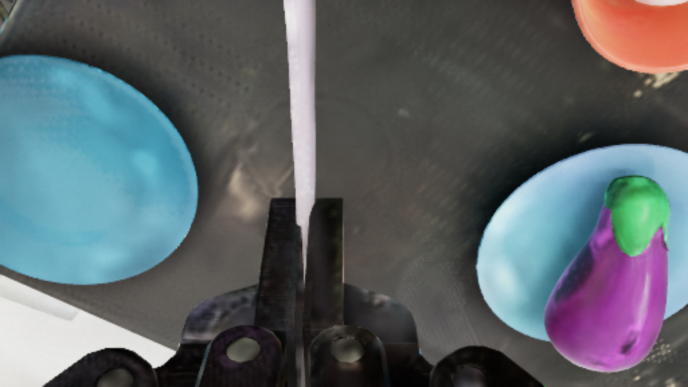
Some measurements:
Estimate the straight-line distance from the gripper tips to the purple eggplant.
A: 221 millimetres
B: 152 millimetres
B
